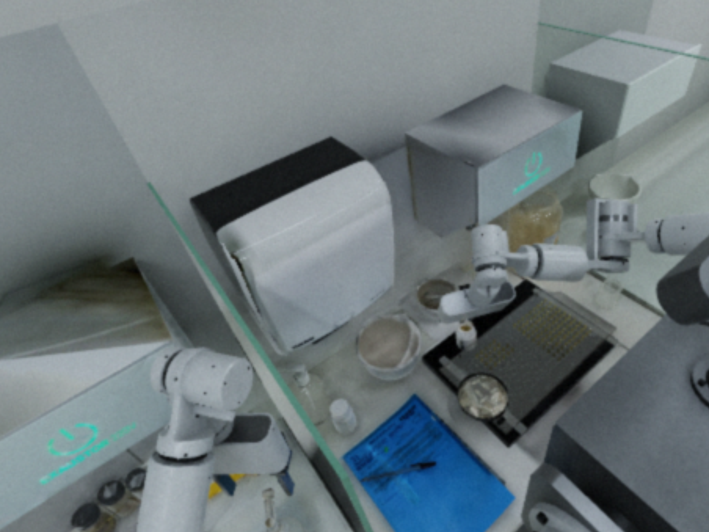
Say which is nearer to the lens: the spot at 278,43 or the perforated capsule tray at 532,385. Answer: spot at 278,43
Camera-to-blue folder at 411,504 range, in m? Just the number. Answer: 0.941
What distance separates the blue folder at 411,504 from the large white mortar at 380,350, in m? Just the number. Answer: 0.385
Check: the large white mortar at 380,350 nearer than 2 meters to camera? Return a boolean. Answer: true
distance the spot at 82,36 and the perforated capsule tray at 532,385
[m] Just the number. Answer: 1.042
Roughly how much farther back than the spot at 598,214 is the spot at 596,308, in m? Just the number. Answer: 0.359
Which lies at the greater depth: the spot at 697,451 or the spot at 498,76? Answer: spot at 498,76
